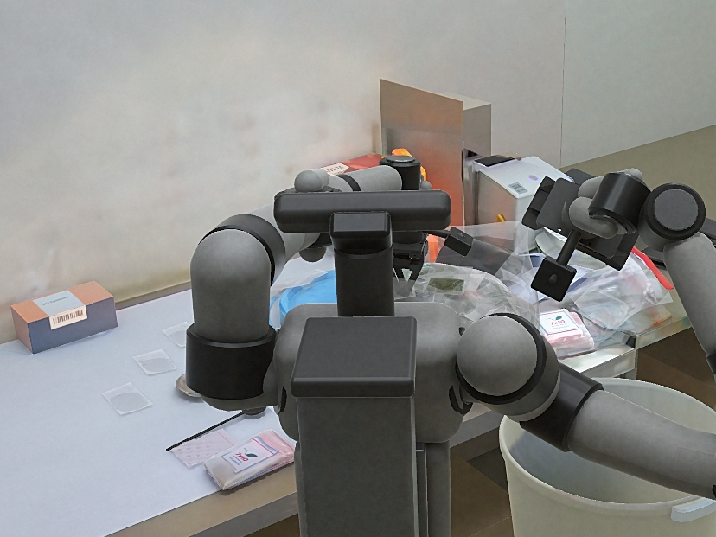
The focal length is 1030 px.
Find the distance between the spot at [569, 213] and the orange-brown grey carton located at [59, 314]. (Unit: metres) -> 1.12 meters
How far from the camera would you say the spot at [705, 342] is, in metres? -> 1.08 meters
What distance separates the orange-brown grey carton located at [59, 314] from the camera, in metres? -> 1.95 meters
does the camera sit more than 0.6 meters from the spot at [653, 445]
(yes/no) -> yes
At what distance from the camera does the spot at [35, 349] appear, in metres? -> 1.94 meters
